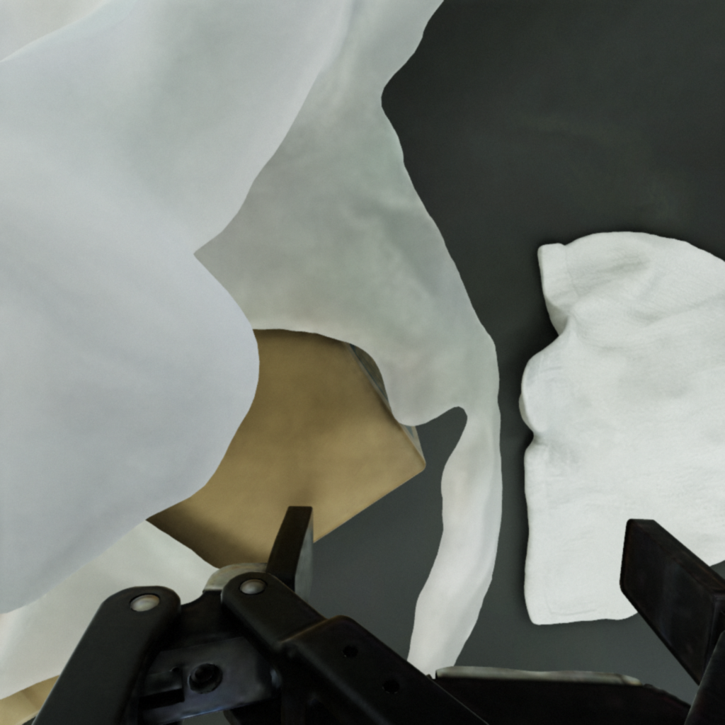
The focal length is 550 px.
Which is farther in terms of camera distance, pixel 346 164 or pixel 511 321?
pixel 511 321

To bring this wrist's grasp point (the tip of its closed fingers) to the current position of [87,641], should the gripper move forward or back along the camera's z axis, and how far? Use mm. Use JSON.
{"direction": "back", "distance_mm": 76}

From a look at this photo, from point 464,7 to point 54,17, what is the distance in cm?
35.7

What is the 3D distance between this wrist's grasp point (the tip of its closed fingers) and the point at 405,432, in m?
0.031

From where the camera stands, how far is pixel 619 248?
1.338 feet

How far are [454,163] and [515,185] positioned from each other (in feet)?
0.154

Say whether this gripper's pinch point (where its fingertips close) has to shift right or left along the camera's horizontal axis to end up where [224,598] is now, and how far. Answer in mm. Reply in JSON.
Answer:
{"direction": "left", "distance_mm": 55}

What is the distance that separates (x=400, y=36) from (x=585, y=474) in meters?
0.381

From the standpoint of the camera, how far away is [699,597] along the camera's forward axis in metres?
0.118

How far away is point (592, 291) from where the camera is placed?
1.330ft

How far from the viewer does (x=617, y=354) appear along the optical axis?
415 millimetres

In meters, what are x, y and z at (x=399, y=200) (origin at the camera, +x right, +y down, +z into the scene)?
(0.010, -0.043, 0.146)

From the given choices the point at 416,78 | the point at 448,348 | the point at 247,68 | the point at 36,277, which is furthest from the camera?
the point at 416,78

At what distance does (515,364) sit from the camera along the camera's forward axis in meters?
0.430

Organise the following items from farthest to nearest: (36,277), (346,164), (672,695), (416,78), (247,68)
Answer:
(416,78) > (346,164) > (672,695) > (247,68) > (36,277)

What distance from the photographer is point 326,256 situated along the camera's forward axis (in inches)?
5.82

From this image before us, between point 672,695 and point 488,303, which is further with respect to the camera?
point 488,303

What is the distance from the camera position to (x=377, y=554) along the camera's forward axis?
458 millimetres

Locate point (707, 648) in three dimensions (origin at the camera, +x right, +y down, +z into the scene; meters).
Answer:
(0.072, 0.059, 0.115)

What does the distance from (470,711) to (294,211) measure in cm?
11.4

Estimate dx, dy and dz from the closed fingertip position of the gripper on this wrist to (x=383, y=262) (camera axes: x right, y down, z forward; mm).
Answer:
(-23, -75, -14)

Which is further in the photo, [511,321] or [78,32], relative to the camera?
[511,321]

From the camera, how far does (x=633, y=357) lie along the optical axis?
0.413m

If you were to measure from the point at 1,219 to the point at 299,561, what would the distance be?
3.88 inches

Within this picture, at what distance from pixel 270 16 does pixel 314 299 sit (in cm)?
9.1

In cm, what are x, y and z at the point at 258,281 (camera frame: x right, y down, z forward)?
(-2.8, -2.2, 14.8)

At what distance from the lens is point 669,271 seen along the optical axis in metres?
0.408
